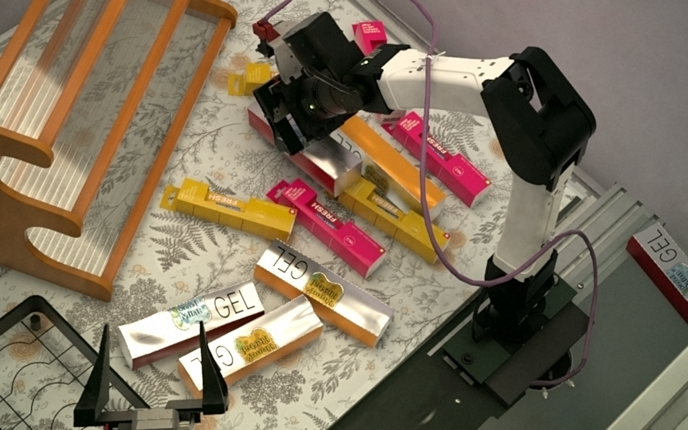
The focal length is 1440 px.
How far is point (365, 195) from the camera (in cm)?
194.2
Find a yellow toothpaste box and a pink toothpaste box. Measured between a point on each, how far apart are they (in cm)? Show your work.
Yellow toothpaste box: at (209, 204), depth ≈ 189.7 cm
Pink toothpaste box: at (459, 173), depth ≈ 198.8 cm
Gap in the image plane ≈ 34.1 cm
Depth gap = 198.8 - 189.7 = 9.1 cm
Distance = sqrt(gap in the image plane^2 + depth gap^2) = sqrt(34.1^2 + 9.1^2) = 35.3 cm
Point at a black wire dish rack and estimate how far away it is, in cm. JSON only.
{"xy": [20, 312], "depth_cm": 176.6}
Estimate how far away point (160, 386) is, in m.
1.79
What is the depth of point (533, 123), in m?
1.56
